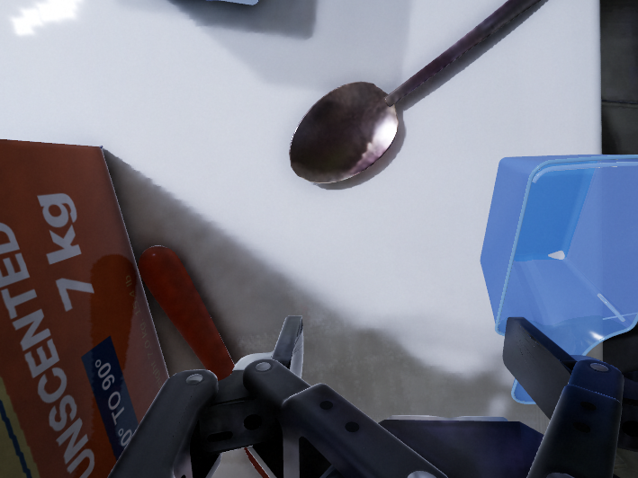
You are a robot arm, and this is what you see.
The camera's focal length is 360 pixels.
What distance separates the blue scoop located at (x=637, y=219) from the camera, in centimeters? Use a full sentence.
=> The blue scoop located at (x=637, y=219) lies at roughly 13.9 cm from the camera.
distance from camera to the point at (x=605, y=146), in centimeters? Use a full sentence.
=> The distance between the lens and the point at (x=605, y=146) is 100.0 cm.
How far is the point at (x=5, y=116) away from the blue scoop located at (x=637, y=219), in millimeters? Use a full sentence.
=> The distance of the point at (x=5, y=116) from the blue scoop located at (x=637, y=219) is about 290 mm.
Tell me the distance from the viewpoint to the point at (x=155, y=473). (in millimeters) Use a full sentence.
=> From the lens, the point at (x=155, y=473) is about 71 mm away.
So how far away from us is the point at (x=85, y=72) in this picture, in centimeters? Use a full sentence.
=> In camera coordinates, the point at (x=85, y=72) has a depth of 17.7 cm.
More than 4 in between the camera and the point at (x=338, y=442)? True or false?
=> False.
